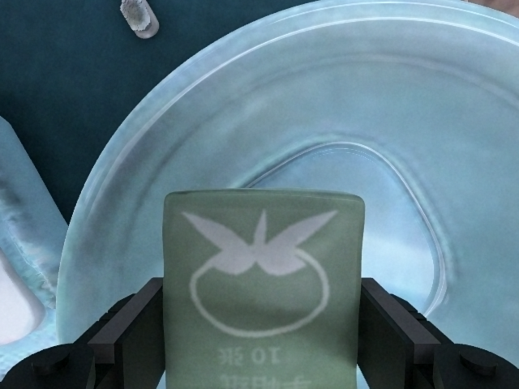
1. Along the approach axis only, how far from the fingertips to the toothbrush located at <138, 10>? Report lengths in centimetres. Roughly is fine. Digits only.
11
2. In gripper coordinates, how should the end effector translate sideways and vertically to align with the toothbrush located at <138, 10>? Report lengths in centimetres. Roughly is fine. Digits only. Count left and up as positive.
+8, +14
